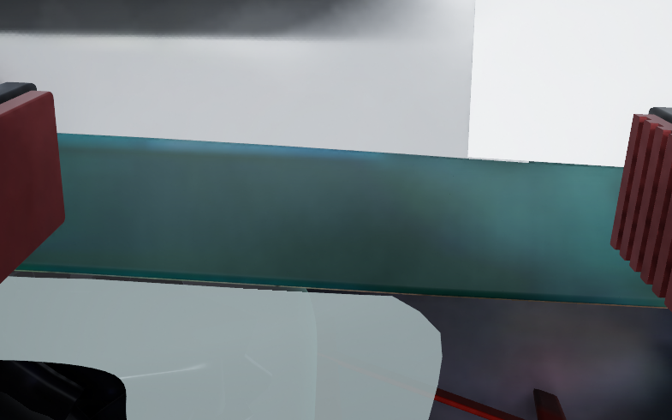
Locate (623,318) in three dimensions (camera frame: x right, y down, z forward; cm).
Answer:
(36.2, 13.6, 89.5)

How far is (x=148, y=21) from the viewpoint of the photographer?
7.01 inches

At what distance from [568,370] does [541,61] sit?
80.7 centimetres

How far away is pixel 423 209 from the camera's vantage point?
0.18 metres

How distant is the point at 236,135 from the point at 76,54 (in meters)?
0.05

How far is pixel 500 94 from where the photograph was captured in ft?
0.56

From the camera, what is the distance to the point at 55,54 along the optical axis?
0.18 metres

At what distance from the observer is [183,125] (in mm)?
178

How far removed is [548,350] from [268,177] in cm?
80.0

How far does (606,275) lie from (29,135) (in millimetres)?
134

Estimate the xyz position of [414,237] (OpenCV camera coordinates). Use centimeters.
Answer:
(2.0, 0.7, 17.6)

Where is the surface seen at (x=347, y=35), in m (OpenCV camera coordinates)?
(0.003, -0.043, 0.175)

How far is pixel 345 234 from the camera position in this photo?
178mm

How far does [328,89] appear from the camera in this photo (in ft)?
0.57

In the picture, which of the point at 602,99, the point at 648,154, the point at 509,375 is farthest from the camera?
the point at 509,375

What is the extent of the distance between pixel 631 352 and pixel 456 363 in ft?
0.72

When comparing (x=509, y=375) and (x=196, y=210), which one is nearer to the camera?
(x=196, y=210)

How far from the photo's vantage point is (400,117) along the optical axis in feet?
0.57

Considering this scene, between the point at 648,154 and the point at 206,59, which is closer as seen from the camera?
the point at 648,154

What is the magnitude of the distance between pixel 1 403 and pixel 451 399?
0.56 metres

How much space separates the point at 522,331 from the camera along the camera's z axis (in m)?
0.90

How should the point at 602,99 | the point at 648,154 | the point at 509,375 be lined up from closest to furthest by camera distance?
the point at 648,154 < the point at 602,99 < the point at 509,375
